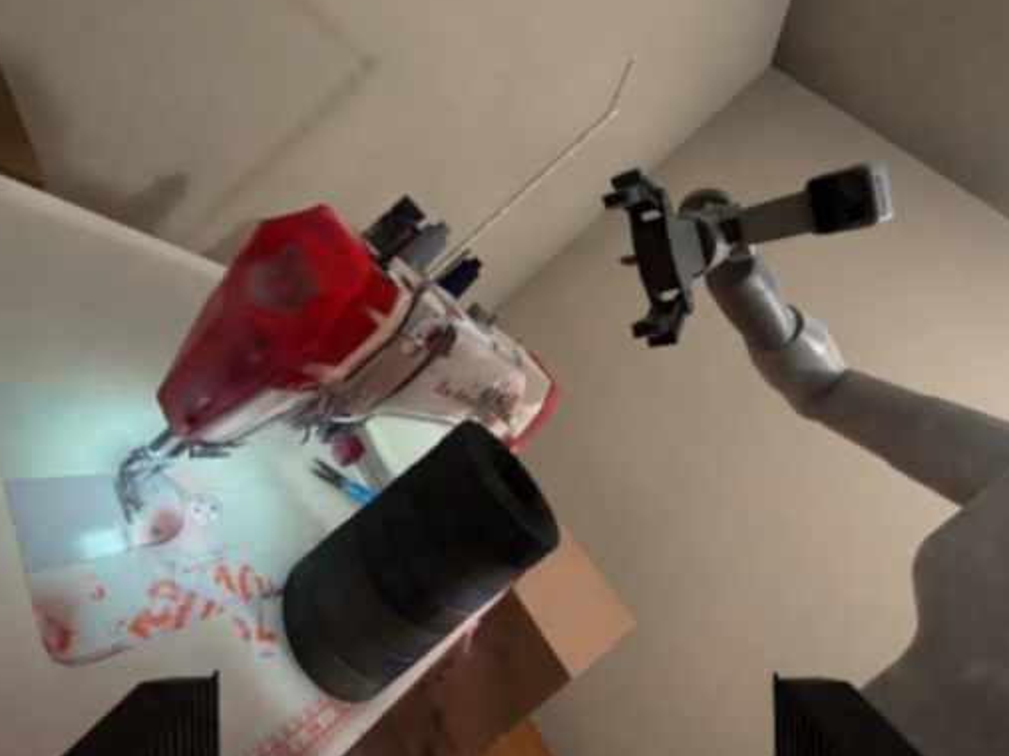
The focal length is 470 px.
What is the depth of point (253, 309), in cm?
24.5
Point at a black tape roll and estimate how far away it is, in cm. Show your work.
Location: (341, 593)
Endpoints: (362, 507), (460, 624)
Span in the image = sqrt((460 - 362)**2 + (624 - 507)**2) = 153 px
Physical span ~ 10.6 cm
Distance = focal length * physical span / span in the image = 470 * 10.6 / 153 = 32.6 cm
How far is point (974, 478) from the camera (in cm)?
40.1
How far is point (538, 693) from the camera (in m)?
0.71
